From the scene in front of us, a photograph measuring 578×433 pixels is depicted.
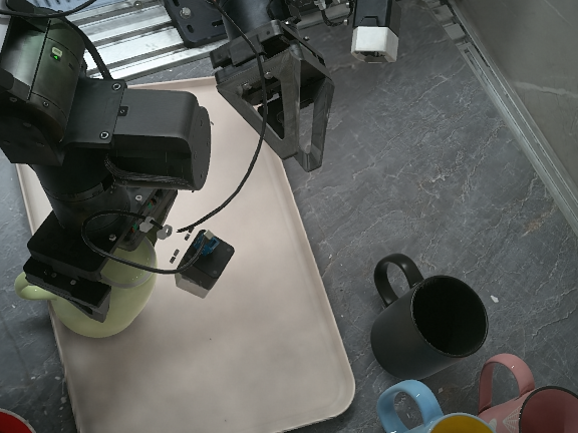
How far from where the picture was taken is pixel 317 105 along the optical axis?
763 millimetres

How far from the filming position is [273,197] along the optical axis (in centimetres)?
95.1

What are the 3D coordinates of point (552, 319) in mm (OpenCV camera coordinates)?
(293, 115, 1011)

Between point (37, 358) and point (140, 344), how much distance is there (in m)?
0.094

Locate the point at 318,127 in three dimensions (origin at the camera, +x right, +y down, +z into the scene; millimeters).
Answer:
(25, -75, 759)

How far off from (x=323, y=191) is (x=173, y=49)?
0.229 metres

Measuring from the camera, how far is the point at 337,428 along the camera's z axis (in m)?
0.878

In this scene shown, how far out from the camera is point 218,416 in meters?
0.840

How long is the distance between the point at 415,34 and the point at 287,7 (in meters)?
0.403

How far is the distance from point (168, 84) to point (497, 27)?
0.475 meters

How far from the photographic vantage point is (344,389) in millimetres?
889

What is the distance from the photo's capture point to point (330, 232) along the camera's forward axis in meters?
0.962

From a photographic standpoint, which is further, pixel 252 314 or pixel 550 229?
pixel 550 229

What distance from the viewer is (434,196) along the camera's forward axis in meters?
1.024

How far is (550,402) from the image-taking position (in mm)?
867

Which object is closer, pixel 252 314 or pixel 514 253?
pixel 252 314

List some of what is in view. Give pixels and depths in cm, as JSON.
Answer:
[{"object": "black mug", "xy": [434, 309], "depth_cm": 93.1}]

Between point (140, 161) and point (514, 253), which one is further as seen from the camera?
point (514, 253)
